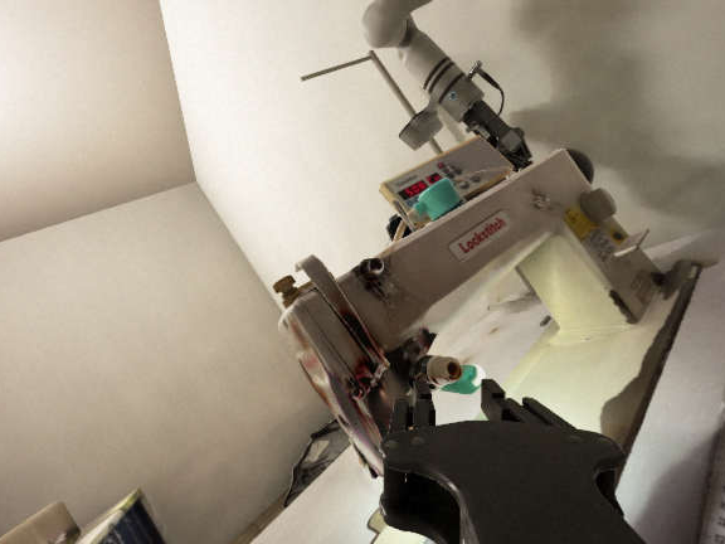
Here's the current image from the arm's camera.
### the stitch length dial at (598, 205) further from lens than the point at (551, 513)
yes

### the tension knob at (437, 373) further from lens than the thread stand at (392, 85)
no

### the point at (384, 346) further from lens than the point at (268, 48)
no

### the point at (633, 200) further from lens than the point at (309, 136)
no

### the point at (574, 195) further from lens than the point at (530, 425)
yes

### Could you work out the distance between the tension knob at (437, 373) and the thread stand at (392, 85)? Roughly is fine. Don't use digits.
sixty-seven centimetres

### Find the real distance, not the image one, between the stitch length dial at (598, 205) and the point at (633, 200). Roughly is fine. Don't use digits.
eighteen centimetres

